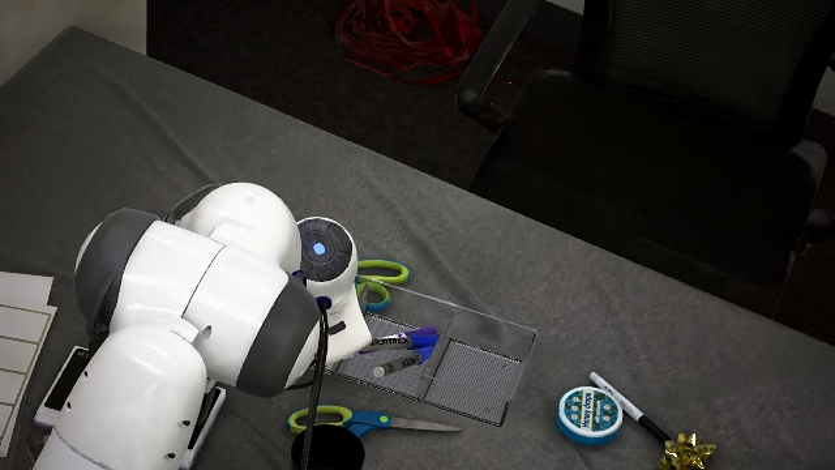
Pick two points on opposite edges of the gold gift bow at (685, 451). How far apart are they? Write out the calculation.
True size ≈ 5.8 cm
Edges: (665, 451), (714, 451)
Size in the image = 714 − 665 = 49 px
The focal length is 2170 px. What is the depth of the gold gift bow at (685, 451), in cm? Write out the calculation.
Distance from the camera = focal length × true size ÷ size in the image = 2170 × 5.8 ÷ 49 = 256.9 cm
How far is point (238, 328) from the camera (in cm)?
182.7
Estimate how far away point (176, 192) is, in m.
2.84
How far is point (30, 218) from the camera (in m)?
2.78
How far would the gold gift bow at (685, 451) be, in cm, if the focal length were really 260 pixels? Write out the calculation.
Distance from the camera = focal length × true size ÷ size in the image = 260 × 5.8 ÷ 49 = 30.8 cm
